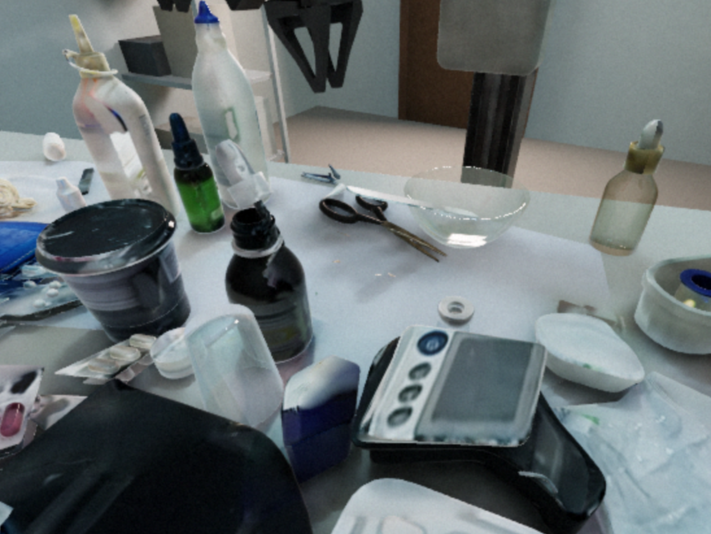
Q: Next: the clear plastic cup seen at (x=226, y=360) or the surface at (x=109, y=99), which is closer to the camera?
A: the clear plastic cup seen at (x=226, y=360)
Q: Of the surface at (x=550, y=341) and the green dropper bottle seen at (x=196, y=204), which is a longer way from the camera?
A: the green dropper bottle seen at (x=196, y=204)
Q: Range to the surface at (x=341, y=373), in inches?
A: approximately 9.0 inches
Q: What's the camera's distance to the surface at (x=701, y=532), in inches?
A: approximately 6.8 inches
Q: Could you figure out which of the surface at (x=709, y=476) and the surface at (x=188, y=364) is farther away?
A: the surface at (x=188, y=364)
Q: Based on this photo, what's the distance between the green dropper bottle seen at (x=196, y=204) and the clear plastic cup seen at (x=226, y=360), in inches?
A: approximately 9.4 inches
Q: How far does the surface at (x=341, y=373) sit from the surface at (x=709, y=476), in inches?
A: approximately 7.8 inches
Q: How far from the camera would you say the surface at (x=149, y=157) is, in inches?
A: approximately 16.0 inches
